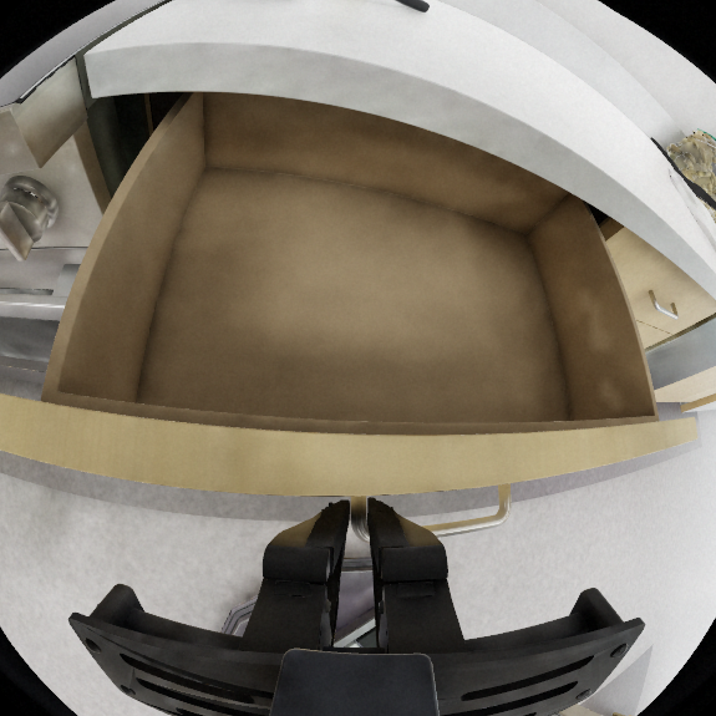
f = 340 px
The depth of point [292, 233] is 265 millimeters.
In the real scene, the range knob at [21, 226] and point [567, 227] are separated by 495 millimeters, point to point.
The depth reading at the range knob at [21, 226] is 145 millimeters.
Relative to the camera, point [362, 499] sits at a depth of 160 millimeters.
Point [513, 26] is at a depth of 396 millimeters.
